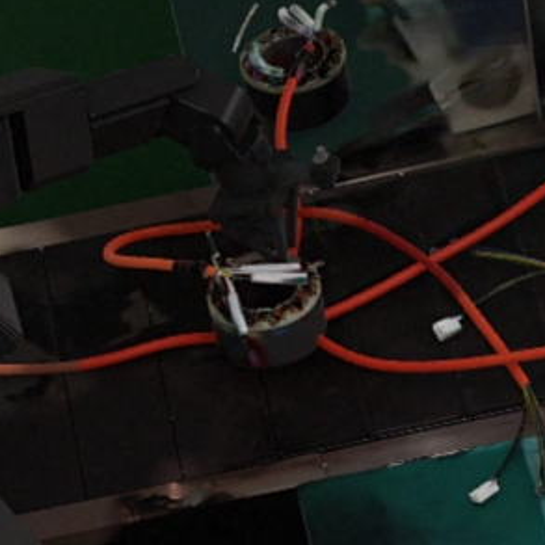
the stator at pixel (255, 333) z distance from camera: 4.46 m.
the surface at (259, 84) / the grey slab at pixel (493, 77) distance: 0.27 m.
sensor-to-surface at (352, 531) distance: 4.29 m.
